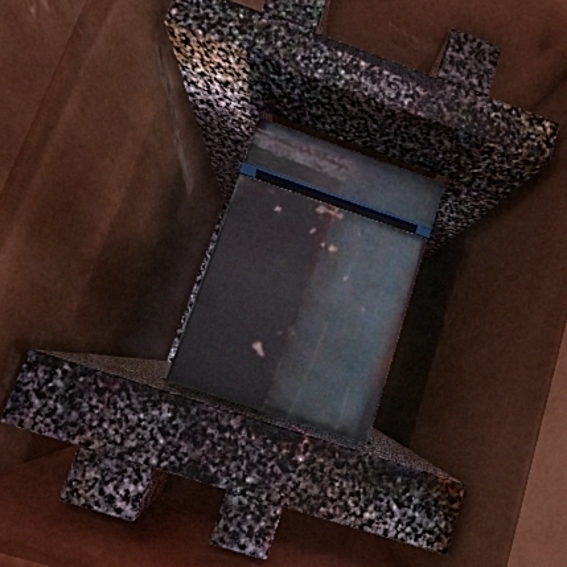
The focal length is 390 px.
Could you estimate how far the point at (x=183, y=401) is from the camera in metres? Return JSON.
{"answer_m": 0.235}
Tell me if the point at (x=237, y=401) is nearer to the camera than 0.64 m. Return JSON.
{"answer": true}
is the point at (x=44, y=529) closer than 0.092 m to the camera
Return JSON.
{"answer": false}
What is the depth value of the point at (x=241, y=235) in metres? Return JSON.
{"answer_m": 0.327}
